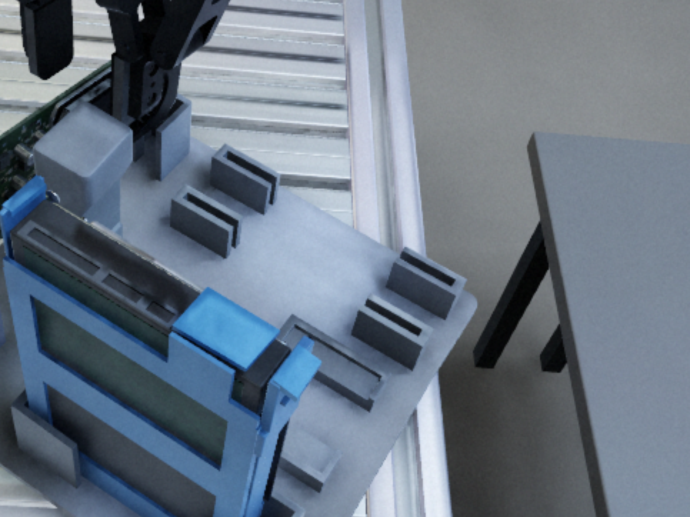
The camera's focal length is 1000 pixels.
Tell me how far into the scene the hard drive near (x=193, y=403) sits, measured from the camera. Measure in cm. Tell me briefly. Approximately 32.7 centimeters.
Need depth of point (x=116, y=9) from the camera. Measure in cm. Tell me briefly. Maybe 37.7 centimeters.
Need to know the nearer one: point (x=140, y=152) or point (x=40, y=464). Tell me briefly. Point (x=40, y=464), I think.
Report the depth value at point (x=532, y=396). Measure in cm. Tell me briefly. 128.4 centimeters from the camera.
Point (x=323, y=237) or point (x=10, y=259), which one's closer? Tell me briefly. It's point (x=10, y=259).
